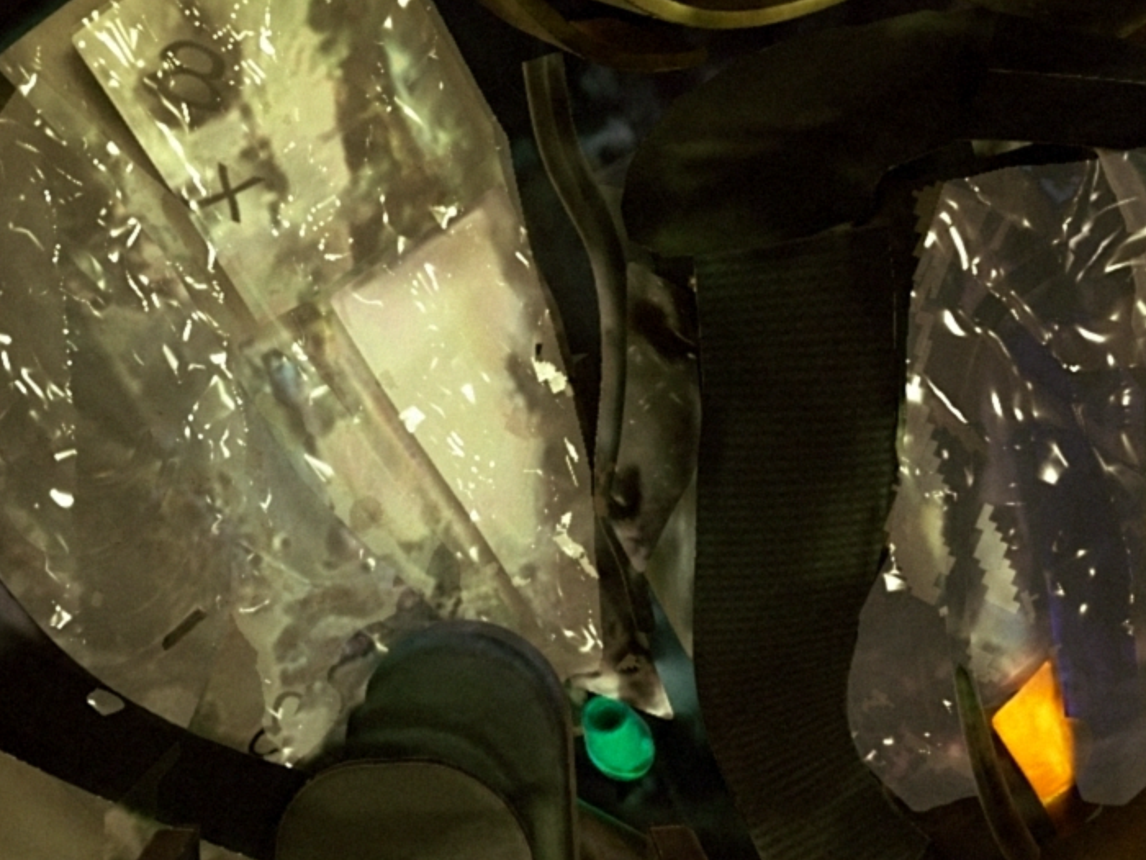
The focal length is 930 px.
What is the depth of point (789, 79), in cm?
14.2
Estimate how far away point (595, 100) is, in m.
0.192
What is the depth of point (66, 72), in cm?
14.5
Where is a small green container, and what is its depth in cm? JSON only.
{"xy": [609, 726], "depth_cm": 22.0}
